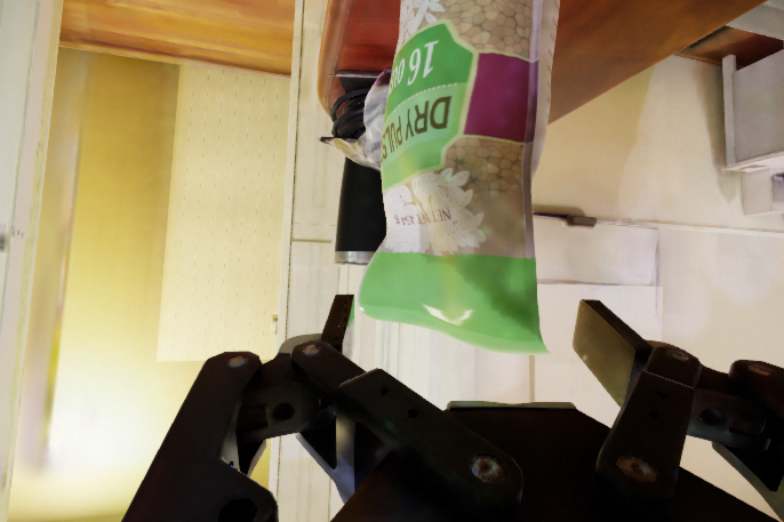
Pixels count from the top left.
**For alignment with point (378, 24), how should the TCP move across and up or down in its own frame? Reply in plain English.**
The alignment correction needed for point (378, 24) in the end effector's frame is 37 millimeters to the left and 141 millimeters up.

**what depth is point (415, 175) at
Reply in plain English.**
In this image, the depth of point (415, 175) is roughly 172 millimeters.

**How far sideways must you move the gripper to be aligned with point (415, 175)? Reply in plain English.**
For the fingers to line up with point (415, 175), the hand should shift 18 millimeters to the left.

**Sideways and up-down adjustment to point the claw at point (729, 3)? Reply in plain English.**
To aim the arm at point (729, 3), jog it 196 millimeters to the right and 146 millimeters up.

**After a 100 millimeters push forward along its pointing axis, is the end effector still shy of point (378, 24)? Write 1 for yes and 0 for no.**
1

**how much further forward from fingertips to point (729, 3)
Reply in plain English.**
Point (729, 3) lies ahead of the gripper tips, along the gripper axis, by 148 millimeters.

